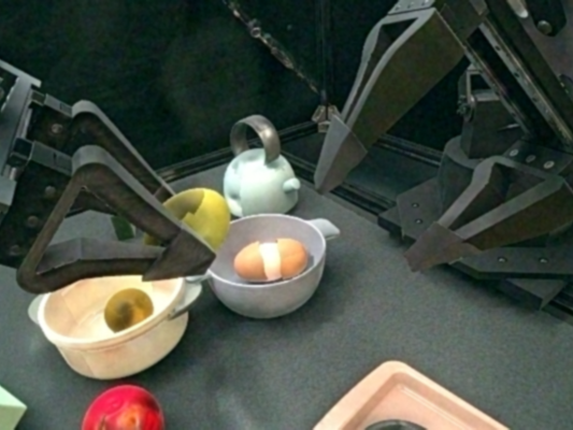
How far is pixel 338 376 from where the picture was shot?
1.073 feet

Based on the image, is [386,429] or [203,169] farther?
[203,169]

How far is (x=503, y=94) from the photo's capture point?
194 millimetres

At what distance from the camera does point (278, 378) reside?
330mm

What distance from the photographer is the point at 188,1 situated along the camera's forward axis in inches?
23.38

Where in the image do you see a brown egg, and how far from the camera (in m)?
(252, 256), 0.405 m

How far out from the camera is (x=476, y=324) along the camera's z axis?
36.2 centimetres

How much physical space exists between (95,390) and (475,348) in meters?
0.31

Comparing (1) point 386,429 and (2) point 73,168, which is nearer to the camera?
(2) point 73,168

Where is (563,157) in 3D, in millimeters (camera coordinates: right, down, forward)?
(126, -26, 185)

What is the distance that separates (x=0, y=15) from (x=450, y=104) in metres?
0.61

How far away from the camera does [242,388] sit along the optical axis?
1.065ft

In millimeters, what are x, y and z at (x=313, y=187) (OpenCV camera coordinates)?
(40, -41, 609)

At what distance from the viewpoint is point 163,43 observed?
59.6cm

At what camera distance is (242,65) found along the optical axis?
682 mm

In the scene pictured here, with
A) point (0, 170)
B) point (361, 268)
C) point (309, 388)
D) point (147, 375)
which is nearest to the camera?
point (0, 170)

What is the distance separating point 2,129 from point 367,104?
12.7 cm

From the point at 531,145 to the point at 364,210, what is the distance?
0.34 m
